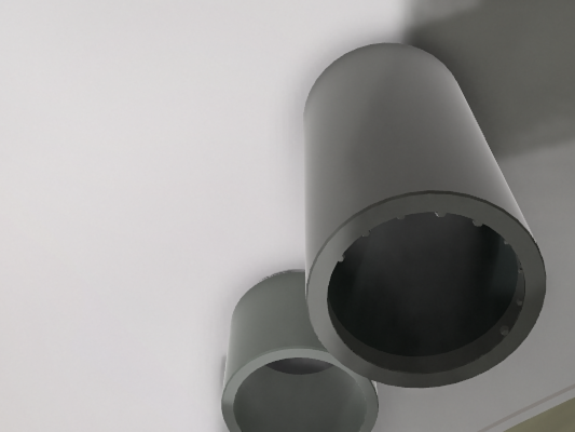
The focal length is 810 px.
So how far away from us is pixel x=359, y=91 in this picture?
(A) 37.4 centimeters
(B) 11.1 centimeters
(C) 20.4 centimeters
(D) 68.6 centimeters
Answer: B
which is deeper pixel x=351, y=388 or pixel x=496, y=204
(A) pixel x=496, y=204
(B) pixel x=351, y=388
Answer: B
Please determine whether pixel x=381, y=323 is closer to the camera than pixel x=348, y=390.
(A) No
(B) Yes
Answer: B
